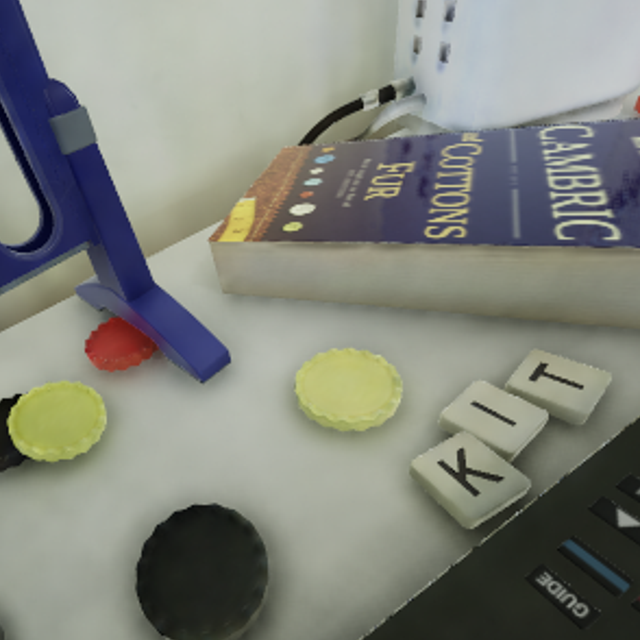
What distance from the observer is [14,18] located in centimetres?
9.8

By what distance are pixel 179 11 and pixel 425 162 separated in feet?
0.513

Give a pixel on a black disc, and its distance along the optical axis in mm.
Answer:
[207, 595], 86 mm

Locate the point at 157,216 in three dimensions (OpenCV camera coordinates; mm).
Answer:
(-117, -65, 268)

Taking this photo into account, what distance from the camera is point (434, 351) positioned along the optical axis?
0.159 meters

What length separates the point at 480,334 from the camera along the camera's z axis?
6.53 inches

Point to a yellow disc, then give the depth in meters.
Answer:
(42,427), 0.114 meters

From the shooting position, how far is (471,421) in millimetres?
129

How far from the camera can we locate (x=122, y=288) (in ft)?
0.476

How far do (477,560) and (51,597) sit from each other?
0.098 metres

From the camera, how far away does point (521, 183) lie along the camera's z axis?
18.7 cm

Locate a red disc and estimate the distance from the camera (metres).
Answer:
(131, 345), 0.155 metres

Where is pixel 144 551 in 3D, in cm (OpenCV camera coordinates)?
(-4.6, 6.0, 9.1)

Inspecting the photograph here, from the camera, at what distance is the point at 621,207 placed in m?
0.168

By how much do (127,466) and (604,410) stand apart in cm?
13.6

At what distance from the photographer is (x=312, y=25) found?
0.300 m
